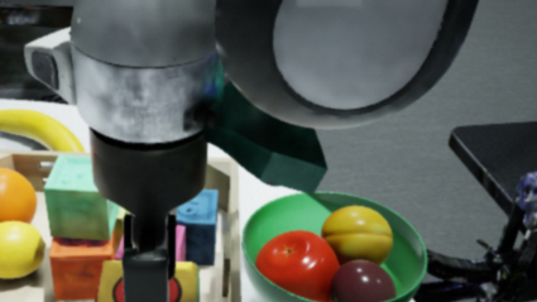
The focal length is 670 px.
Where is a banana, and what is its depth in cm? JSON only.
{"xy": [8, 119], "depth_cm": 82.0}
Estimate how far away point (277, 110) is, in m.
0.29
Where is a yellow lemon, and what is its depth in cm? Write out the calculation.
Location: (0, 240)
Edges: (10, 221), (10, 277)
Size in pixels = 277 - 221 = 56 px
Physical size ≈ 5.1 cm
Distance from the camera = focal length × physical size / size in pixels = 670 × 5.1 / 56 = 61.0 cm
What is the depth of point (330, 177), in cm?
211.2
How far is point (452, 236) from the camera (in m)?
1.90
